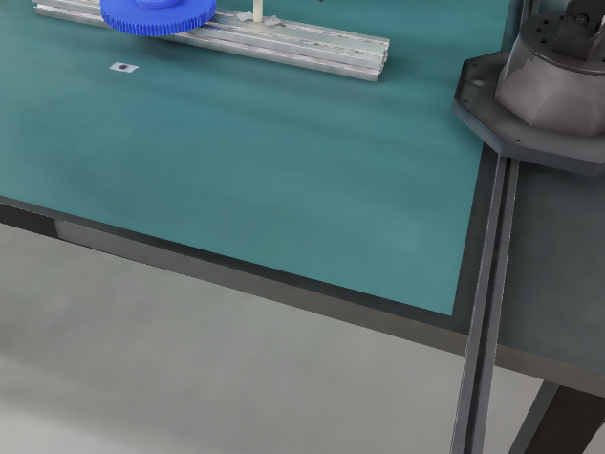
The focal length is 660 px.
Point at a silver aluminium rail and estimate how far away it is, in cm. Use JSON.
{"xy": [325, 46], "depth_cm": 83.5}
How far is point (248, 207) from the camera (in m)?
0.641
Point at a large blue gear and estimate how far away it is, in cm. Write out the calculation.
Location: (140, 9)
Edges: (99, 5), (216, 5)
Span in the image = 216 - 99 = 117 px
Physical span ≈ 15.1 cm
Depth = focal length · physical span / span in the image = 660 · 15.1 / 117 = 85.2 cm
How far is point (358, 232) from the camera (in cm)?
61.6
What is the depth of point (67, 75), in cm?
82.4
